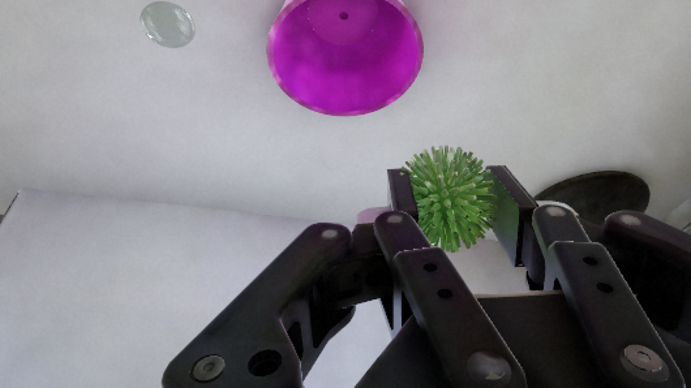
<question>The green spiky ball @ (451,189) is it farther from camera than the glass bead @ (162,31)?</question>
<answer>No.</answer>
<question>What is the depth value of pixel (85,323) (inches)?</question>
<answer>9.2</answer>
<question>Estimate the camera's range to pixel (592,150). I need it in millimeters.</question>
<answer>259</answer>
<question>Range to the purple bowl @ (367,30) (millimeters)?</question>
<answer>187</answer>
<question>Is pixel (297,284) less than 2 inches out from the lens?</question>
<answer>No.</answer>
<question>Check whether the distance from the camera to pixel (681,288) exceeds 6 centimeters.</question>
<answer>Yes.</answer>
